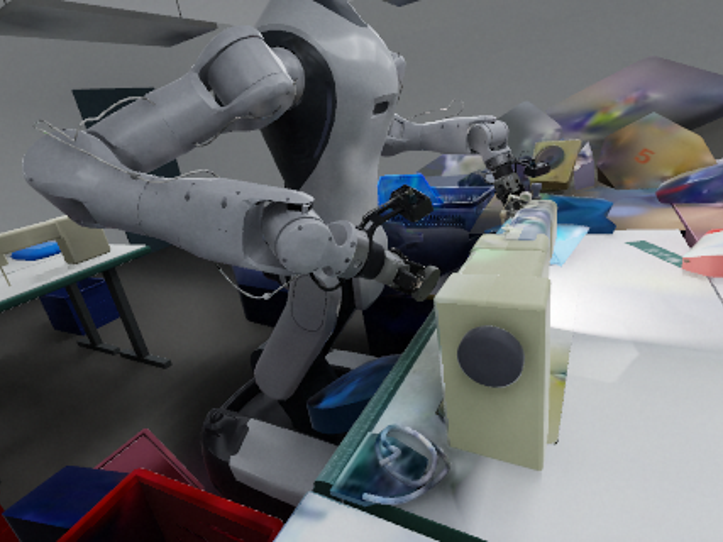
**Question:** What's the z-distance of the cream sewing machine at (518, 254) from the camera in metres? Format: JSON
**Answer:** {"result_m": 0.564}

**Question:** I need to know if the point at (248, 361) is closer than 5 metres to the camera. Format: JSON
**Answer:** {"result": true}

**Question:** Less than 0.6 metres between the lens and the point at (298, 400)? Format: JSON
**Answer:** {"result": false}

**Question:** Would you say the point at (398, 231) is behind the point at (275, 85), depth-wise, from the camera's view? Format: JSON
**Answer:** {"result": true}

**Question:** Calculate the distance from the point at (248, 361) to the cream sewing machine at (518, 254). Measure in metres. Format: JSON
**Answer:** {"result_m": 1.907}

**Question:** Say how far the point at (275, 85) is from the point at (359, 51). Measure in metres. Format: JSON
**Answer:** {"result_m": 0.210}

